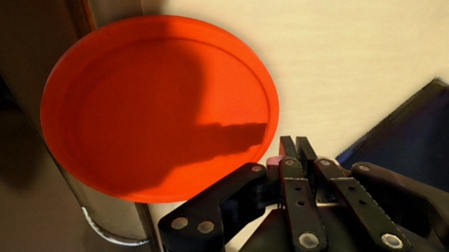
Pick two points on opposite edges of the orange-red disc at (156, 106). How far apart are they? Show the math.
True size ≈ 14.6 cm
Edge pixels: (56, 160), (256, 53)
Size in the image = √((256 - 56)² + (160 - 53)²) = 227 px
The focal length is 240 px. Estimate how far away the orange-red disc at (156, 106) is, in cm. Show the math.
Depth = focal length · true size / size in the image = 240 · 14.6 / 227 = 15.4 cm
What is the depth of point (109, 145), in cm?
16.4
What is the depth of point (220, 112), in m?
0.175
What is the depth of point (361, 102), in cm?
23.1
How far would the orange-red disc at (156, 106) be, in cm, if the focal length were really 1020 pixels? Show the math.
Depth = focal length · true size / size in the image = 1020 · 14.6 / 227 = 65.6 cm
